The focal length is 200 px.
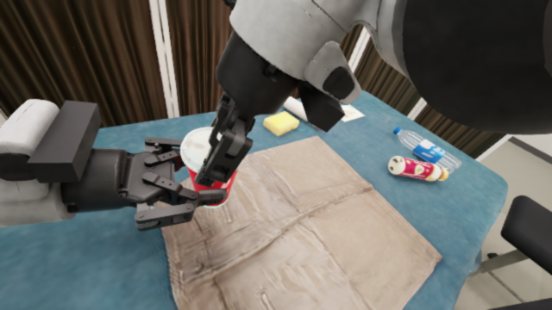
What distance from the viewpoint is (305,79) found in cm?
17.1

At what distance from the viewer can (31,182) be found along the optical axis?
0.573 feet

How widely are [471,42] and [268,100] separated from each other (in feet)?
0.45

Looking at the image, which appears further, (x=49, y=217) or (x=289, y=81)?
(x=49, y=217)

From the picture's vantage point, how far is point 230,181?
28.0 centimetres

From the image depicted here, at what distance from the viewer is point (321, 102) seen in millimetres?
181

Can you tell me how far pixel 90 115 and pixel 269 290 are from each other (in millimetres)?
333

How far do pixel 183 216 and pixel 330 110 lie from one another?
0.697 ft

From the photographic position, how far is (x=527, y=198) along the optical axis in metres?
1.06

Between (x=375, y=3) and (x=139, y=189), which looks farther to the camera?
(x=139, y=189)

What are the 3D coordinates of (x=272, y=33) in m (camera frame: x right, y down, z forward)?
(-0.002, -0.084, 0.137)

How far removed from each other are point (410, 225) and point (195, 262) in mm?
481

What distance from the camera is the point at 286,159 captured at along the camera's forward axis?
1.768 ft

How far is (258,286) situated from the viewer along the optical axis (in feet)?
1.04

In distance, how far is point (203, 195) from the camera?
0.862ft

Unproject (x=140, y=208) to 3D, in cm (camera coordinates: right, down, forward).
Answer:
(-15.5, 6.1, 22.6)

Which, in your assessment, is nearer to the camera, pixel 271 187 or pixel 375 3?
pixel 375 3
